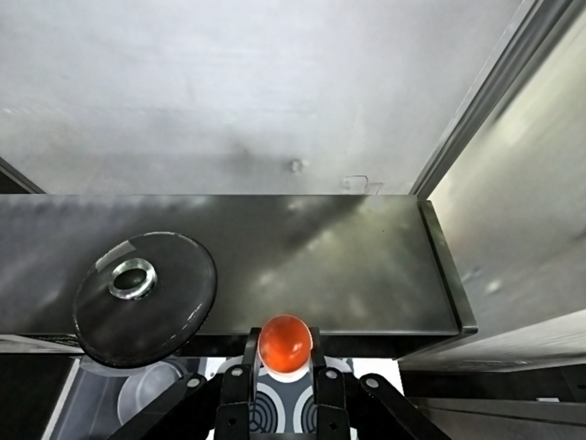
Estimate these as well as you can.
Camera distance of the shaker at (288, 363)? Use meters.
Roughly 0.130 m

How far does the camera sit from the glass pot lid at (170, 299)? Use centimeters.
Roughly 20.9 cm

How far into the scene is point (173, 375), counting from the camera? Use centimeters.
Roughly 55.5 cm

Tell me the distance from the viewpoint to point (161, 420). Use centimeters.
Roughly 9.5 cm

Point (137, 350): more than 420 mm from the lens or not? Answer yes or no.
No

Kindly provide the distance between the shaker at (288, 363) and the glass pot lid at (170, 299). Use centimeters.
Roughly 12.5 cm

